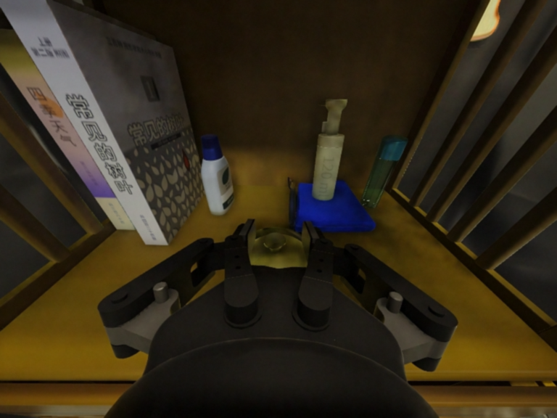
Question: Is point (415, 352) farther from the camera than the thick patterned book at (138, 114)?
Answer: No.

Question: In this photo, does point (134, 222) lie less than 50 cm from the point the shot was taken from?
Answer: Yes.

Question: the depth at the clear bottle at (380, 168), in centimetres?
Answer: 30.7 cm.

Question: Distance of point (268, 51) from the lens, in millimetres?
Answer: 280 mm.

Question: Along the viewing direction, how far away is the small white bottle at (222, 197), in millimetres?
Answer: 300 mm.

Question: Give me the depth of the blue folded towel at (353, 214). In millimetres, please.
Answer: 296 mm.

